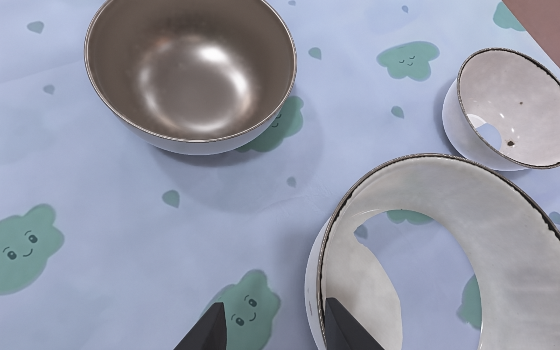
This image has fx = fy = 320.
**What distance is the small metallic bowl at (192, 72) from the camera at?**
10.2 inches

**I'd like to know which is nearer the camera: the spot at (386, 187) or the small white enamel bowl at (509, 107).**
the spot at (386, 187)

**Distance from camera: which is greater, the spot at (491, 284) or the spot at (530, 107)?**
the spot at (530, 107)

**Which of the spot at (494, 277) and the spot at (551, 312) is at the front, depth-wise?**
the spot at (551, 312)

**Guess how far the spot at (251, 4) is from the lens.**
9.1 inches

**Is the spot at (104, 26) less than 4.1 inches out from the lens? Return a boolean.**
false

